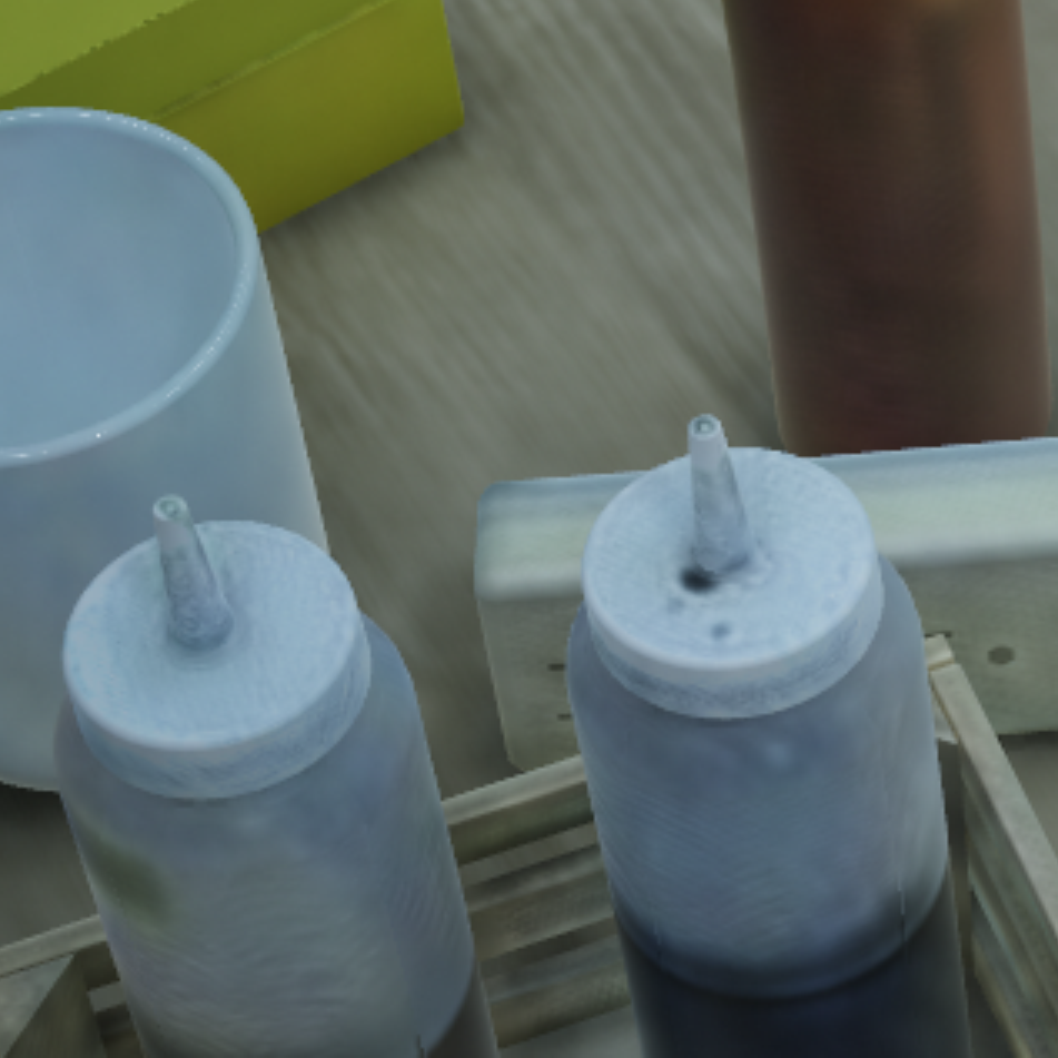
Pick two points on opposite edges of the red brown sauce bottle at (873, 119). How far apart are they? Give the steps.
Actual size ~ 4.7 cm
Edges: (741, 134), (1031, 103)
Size in the image = sqrt((1031 - 741)**2 + (134 - 103)**2) = 292 px
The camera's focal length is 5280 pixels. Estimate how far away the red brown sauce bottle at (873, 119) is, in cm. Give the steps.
Distance from the camera = focal length * actual size / size in the image = 5280 * 4.7 / 292 = 85.0 cm
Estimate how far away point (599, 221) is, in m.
0.964
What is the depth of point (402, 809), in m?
0.707
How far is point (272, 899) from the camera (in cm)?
69.8
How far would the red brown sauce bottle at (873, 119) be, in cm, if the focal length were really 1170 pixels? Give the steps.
Distance from the camera = focal length * actual size / size in the image = 1170 * 4.7 / 292 = 18.8 cm
